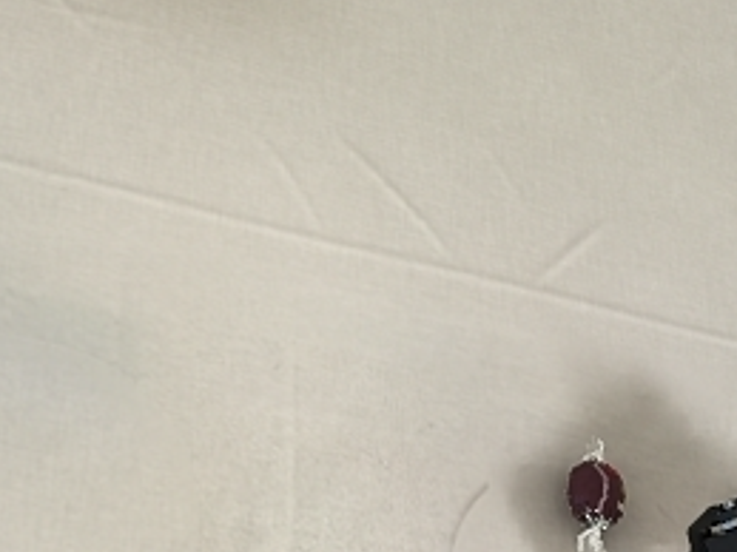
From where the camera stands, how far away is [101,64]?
0.953 m

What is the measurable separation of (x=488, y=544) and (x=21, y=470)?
19.7cm

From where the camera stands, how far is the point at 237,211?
93.7 centimetres

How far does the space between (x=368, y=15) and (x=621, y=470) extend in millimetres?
259

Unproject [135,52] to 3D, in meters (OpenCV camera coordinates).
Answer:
(-0.104, -0.100, 0.965)

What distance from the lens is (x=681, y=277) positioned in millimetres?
1030

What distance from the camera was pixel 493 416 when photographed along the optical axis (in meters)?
0.932

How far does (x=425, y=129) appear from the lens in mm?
1014

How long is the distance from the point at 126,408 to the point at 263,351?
71 millimetres

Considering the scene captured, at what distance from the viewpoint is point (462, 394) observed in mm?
932

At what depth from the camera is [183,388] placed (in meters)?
0.873

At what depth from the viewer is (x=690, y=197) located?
3.495 ft

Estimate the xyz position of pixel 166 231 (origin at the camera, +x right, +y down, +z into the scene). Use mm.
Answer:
(-85, -19, 915)
